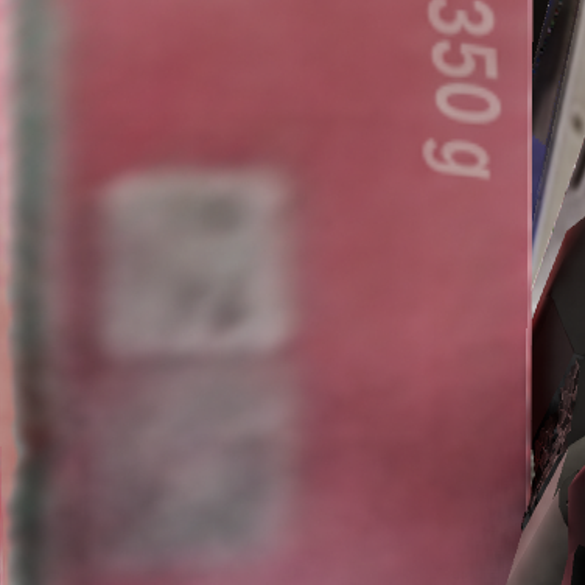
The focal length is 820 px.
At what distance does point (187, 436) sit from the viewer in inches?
4.29

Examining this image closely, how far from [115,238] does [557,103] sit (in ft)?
0.572

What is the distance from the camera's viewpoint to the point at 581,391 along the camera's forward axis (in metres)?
0.100

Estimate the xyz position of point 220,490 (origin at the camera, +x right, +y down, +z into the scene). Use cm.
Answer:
(-1.0, 2.6, 11.0)

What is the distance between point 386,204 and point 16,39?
52 mm

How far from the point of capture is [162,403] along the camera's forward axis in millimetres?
108

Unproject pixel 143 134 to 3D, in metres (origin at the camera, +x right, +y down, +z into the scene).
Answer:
(-0.019, -0.020, 0.103)

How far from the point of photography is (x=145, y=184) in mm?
104

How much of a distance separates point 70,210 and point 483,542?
0.069 metres

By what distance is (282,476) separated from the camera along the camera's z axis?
0.110 metres

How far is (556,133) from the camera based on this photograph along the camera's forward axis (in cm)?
24.1

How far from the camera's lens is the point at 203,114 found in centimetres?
10.3

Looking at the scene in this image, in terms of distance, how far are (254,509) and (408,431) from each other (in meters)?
0.023

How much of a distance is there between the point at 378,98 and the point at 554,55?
15.5cm

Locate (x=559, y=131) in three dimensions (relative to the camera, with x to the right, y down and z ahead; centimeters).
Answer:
(7.8, -4.7, 24.1)

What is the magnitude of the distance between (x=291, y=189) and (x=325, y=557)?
4.9cm

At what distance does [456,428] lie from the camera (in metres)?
0.110

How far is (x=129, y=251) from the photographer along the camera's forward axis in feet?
0.345
